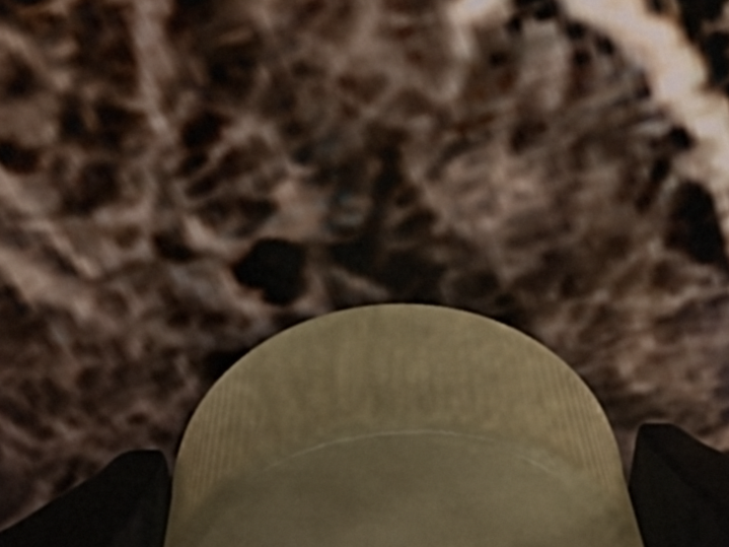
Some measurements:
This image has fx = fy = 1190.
<question>Estimate depth: the surface at (x=250, y=340). Give it in millimetres.</question>
<answer>About 101mm.</answer>
<question>How long would a straight line from the surface at (x=711, y=65) to the surface at (x=669, y=8) be? Give it in millimetres.</question>
<answer>About 6mm.</answer>
<question>The surface at (x=721, y=255) closer than 200mm to the lens? Write 1 for yes and 0 for no.</question>
<answer>1</answer>
